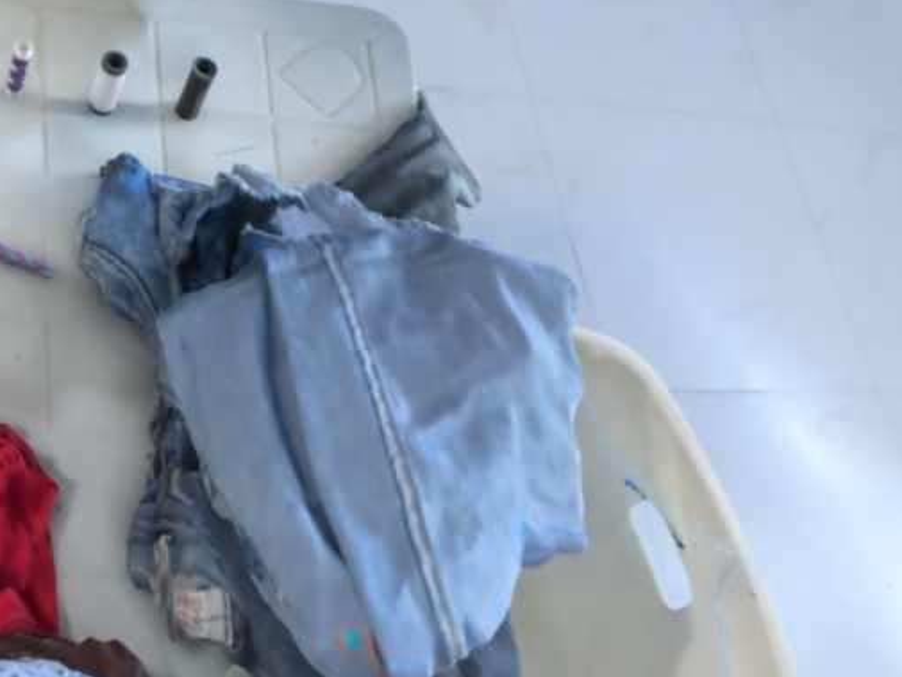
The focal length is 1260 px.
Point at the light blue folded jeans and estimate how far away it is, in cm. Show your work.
Pixel: (445, 418)
Edges: (306, 237), (509, 606)
Size in the image = √((509 - 306)² + (606 - 237)²) = 421 px
Real size ≈ 26.6 cm
Distance from the camera = focal length · real size / size in the image = 1260 · 26.6 / 421 = 79.6 cm
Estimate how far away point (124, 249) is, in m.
0.88
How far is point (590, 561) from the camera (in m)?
0.98
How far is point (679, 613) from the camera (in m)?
0.92
